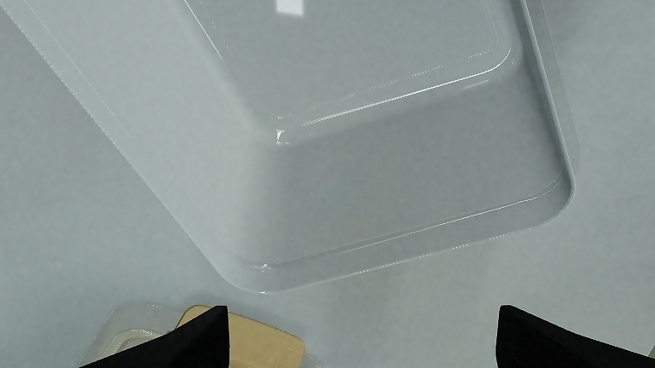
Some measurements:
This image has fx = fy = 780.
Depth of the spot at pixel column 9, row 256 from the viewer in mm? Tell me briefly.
It's roughly 336 mm from the lens.

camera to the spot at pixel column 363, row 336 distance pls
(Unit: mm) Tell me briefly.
Roughly 374 mm from the viewpoint.

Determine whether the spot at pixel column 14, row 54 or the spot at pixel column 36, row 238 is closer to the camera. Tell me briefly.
The spot at pixel column 14, row 54 is closest.

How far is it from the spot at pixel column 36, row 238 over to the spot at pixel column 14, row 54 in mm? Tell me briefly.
I'd say 95 mm.

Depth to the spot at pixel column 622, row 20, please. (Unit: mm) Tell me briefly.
Approximately 249 mm.

